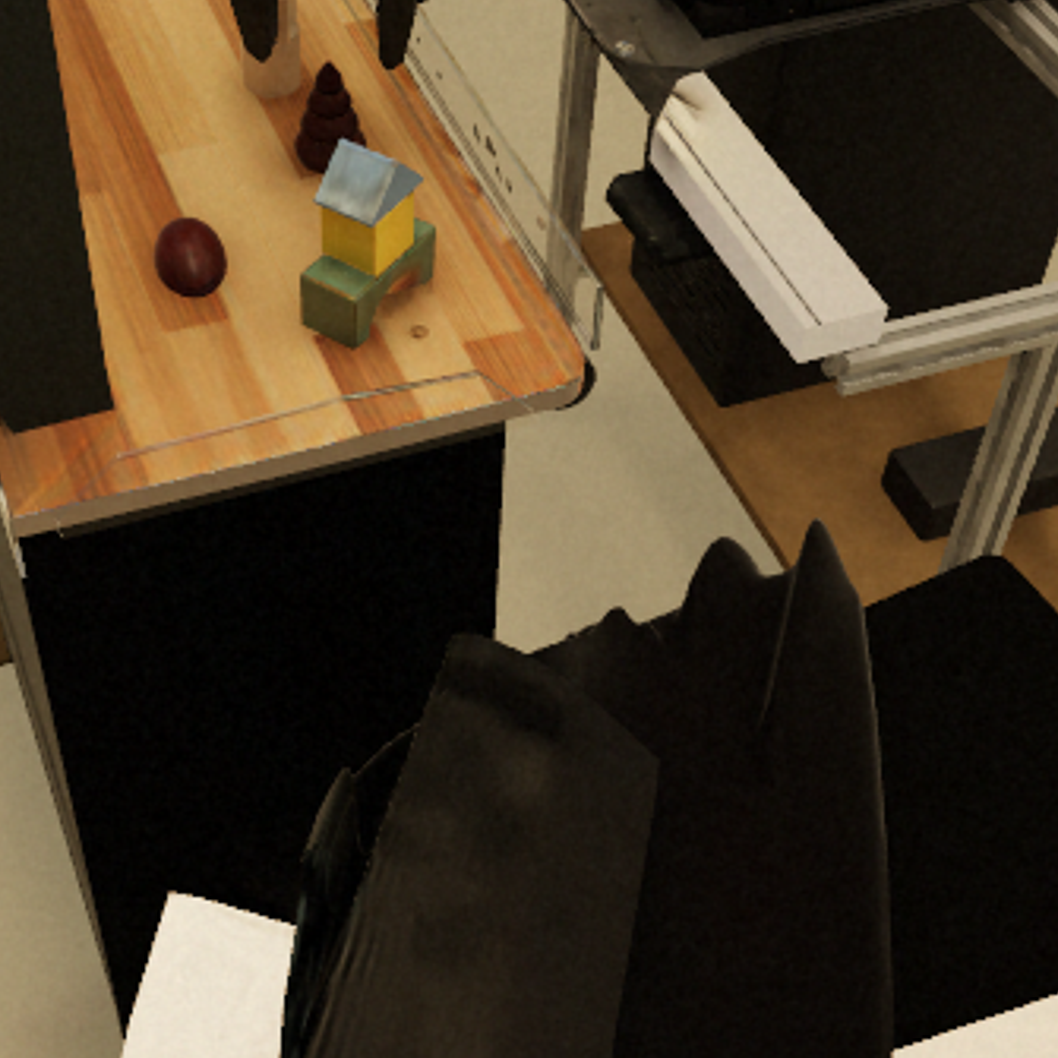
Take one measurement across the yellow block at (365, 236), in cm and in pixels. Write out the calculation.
Real span ≈ 3.9 cm
Edges: (322, 243), (413, 230)
Span in the image = √((413 - 322)² + (243 - 230)²) = 92 px
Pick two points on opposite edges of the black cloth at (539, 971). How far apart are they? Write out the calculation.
Real span ≈ 21.3 cm
Edges: (288, 971), (890, 971)
Span in the image = 890 - 288 = 602 px
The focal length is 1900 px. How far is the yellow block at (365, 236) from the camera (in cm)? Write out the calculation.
Depth = focal length × real span / span in the image = 1900 × 3.9 / 92 = 80.5 cm
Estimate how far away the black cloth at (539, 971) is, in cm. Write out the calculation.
Depth = focal length × real span / span in the image = 1900 × 21.3 / 602 = 67.2 cm
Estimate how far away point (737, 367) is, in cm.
130.5
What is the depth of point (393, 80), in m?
0.948
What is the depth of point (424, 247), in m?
0.830
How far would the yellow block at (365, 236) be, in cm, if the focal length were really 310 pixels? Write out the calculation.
Depth = focal length × real span / span in the image = 310 × 3.9 / 92 = 13.1 cm
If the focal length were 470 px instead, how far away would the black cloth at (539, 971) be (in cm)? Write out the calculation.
Depth = focal length × real span / span in the image = 470 × 21.3 / 602 = 16.6 cm
